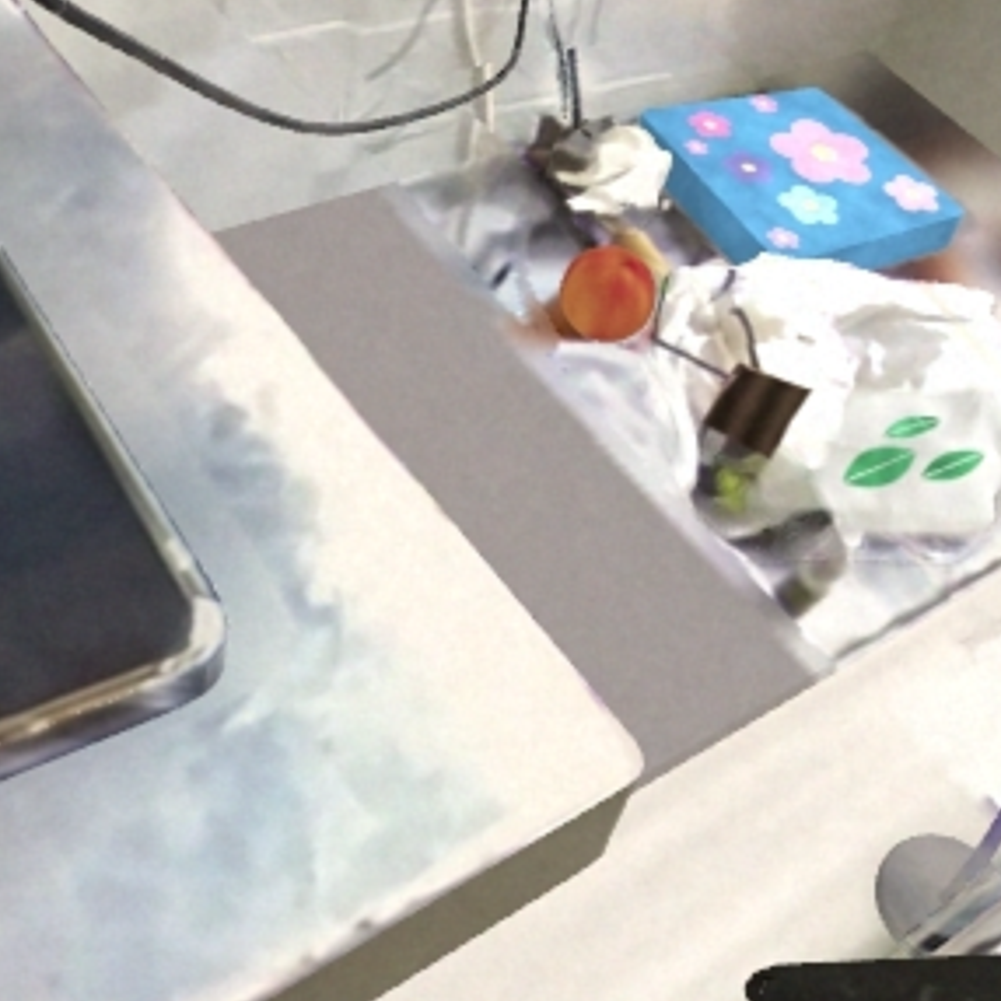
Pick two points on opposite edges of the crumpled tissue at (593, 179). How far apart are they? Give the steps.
Physical size ≈ 8.6 cm
Opposite edges: (550, 158), (654, 210)
Apparent size = √((654 − 550)² + (210 − 158)²) = 116 px
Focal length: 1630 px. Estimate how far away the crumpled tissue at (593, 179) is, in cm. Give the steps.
Depth = focal length × physical size / apparent size = 1630 × 8.6 / 116 = 120.8 cm
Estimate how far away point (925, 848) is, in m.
1.228
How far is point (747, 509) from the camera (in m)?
0.994
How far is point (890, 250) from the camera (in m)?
1.270
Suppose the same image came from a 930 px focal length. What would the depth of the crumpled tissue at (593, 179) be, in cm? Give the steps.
Depth = focal length × physical size / apparent size = 930 × 8.6 / 116 = 68.9 cm
